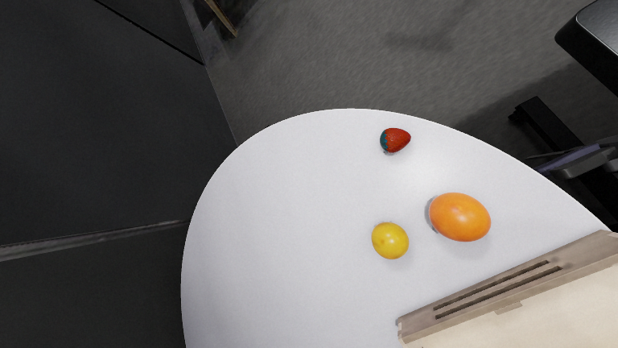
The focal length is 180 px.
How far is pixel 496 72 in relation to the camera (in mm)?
841

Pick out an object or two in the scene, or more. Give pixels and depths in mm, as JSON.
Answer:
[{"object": "red strawberry toy", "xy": [389, 143], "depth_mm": 310}, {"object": "orange fruit toy", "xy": [463, 213], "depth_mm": 241}, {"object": "yellow round fruit", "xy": [388, 245], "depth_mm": 288}]

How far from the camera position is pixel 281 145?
46.0 cm

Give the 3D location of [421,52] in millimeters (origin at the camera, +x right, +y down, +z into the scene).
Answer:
(612, -660, 983)

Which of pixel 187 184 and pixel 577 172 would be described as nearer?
pixel 577 172

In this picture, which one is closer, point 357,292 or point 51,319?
point 357,292

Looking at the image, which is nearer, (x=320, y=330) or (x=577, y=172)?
(x=577, y=172)

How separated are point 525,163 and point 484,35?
2.065ft

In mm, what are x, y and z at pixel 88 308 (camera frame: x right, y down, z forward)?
(-668, 409, 548)

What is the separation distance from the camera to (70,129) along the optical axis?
0.72m

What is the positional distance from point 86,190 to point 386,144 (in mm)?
1033

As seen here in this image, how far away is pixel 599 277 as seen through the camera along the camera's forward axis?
0.742 ft

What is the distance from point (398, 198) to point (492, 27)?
1146 mm

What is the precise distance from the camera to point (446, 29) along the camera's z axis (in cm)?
93.8

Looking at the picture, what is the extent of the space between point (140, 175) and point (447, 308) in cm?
116.3

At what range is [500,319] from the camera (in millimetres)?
263

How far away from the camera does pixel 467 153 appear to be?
294mm

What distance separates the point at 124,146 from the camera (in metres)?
0.85
